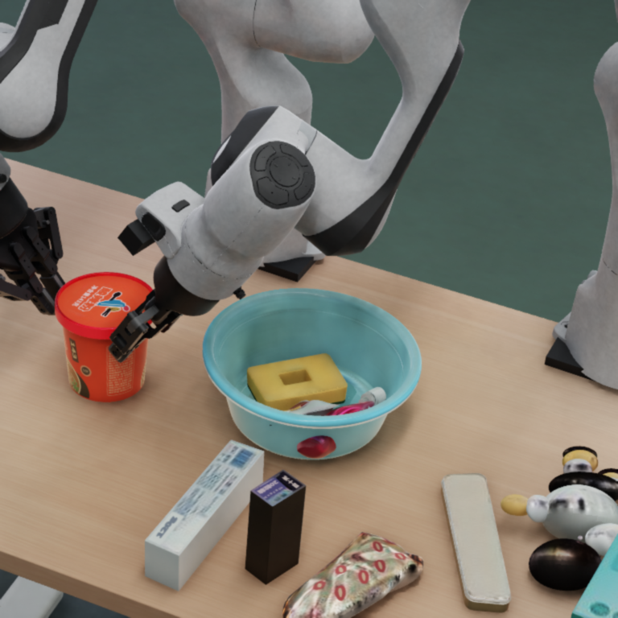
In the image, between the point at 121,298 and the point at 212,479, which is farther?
the point at 121,298

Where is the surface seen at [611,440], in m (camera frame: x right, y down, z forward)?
(0.344, 0.150, 1.854)

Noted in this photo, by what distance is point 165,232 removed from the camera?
1.648 metres

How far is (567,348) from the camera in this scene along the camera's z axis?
1968 mm

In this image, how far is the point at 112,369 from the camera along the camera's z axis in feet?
5.938

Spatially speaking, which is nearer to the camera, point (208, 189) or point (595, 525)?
point (595, 525)

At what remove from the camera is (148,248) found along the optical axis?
209.9 centimetres

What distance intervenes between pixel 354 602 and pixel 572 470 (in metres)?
0.304

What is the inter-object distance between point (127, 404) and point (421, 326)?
1.281 feet

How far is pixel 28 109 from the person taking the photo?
1.596 m

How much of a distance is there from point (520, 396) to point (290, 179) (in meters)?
0.494

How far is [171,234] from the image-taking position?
1641mm

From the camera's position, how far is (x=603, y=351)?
1.912 meters

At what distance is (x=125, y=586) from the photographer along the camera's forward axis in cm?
161.4

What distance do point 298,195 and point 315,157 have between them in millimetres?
93

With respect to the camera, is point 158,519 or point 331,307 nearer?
point 158,519

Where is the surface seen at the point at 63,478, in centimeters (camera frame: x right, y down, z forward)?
(-26.2, 18.0, 173.4)

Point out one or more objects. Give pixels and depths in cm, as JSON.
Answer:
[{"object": "flat case", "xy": [483, 563], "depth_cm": 164.9}, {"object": "gold snack bag", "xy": [365, 575], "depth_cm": 160.6}]
